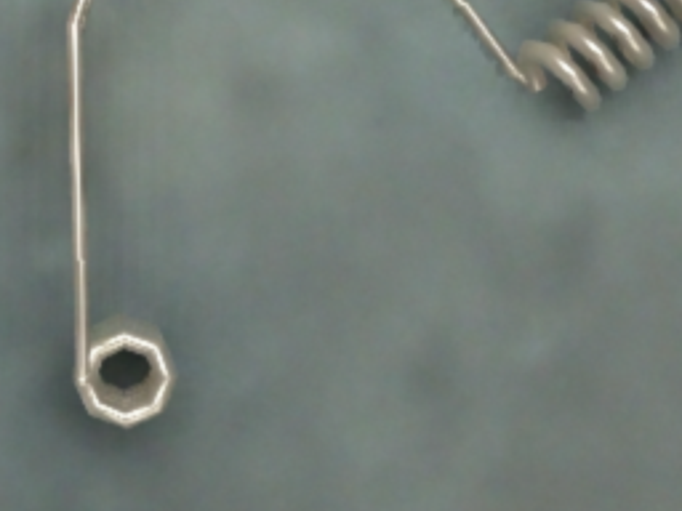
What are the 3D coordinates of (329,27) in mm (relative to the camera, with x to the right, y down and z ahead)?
(-1, -18, 166)

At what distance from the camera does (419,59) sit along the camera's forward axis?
168 millimetres

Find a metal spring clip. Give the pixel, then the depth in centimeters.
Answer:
(86, 368), 14.9 centimeters

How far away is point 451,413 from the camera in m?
0.170

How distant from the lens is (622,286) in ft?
0.561

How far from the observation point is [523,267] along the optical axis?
17.0cm

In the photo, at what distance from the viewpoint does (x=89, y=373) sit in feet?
0.491

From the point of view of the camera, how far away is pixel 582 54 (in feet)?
0.556

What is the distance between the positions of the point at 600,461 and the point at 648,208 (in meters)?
0.021

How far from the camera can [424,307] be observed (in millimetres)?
169

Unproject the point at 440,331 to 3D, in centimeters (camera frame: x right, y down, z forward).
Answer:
(0.8, 0.6, 16.9)

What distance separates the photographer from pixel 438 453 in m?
0.170
